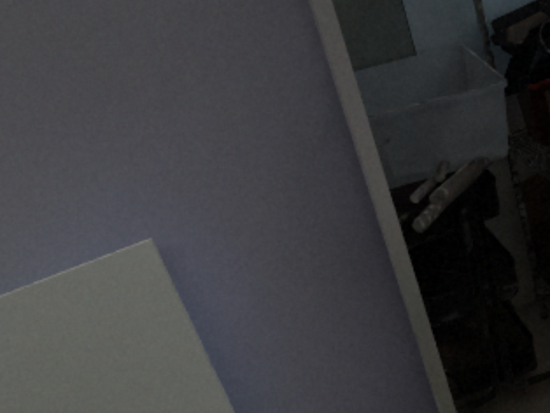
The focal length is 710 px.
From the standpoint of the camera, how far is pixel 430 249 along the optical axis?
7.191 ft

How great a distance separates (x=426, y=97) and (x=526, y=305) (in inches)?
36.66

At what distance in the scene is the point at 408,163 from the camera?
1.83 metres

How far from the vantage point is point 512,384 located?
2.05 m

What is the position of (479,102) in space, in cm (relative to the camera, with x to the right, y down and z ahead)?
(52.6, -26.9, 176.1)

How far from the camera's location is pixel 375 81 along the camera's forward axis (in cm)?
212.3

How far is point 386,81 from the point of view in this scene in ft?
6.97

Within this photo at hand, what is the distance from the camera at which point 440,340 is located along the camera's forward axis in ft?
7.35

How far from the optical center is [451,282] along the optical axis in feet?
6.54

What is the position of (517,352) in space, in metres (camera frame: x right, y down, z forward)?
(0.724, 0.437, 2.040)

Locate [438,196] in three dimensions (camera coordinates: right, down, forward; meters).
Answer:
(0.413, -0.024, 1.739)

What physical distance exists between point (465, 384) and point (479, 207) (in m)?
0.57

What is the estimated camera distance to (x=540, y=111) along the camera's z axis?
196.3 cm

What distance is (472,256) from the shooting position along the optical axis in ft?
6.13
